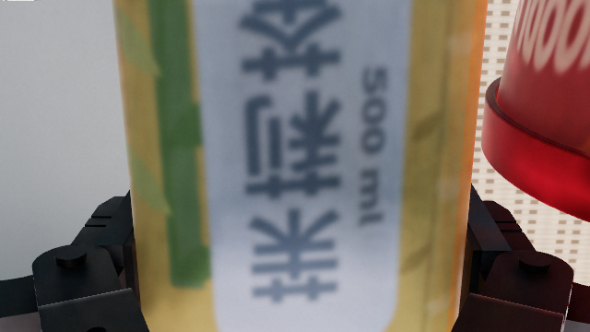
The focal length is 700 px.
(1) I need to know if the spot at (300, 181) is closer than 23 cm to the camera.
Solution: yes
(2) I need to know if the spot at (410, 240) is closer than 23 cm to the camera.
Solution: yes
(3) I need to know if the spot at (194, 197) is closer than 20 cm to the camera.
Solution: yes
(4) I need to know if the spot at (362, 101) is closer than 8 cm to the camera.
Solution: no
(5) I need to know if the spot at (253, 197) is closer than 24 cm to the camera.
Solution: yes
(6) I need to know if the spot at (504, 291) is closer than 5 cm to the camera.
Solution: no
